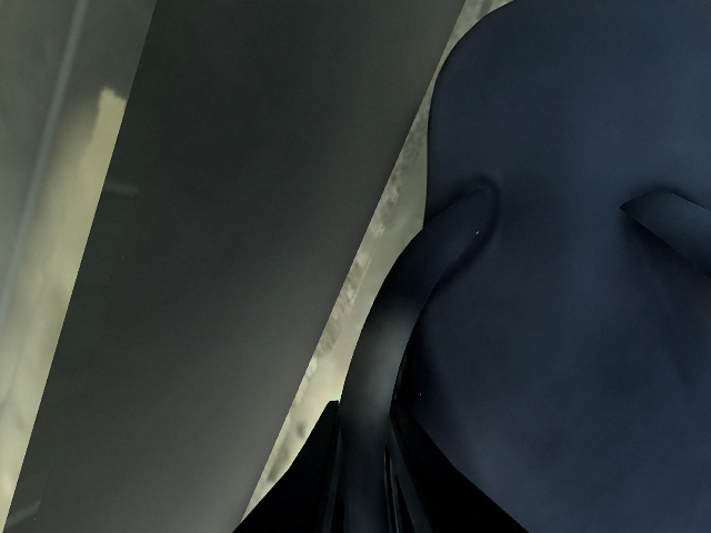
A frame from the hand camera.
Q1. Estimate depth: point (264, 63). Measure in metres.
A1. I'd estimate 0.077 m.

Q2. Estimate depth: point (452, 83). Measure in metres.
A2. I'd estimate 0.095 m.

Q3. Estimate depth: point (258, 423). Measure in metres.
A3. I'd estimate 0.185 m.

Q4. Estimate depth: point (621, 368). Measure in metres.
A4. I'd estimate 0.079 m.

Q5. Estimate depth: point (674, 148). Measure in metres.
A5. I'd estimate 0.077 m.

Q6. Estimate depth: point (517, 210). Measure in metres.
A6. I'd estimate 0.089 m.

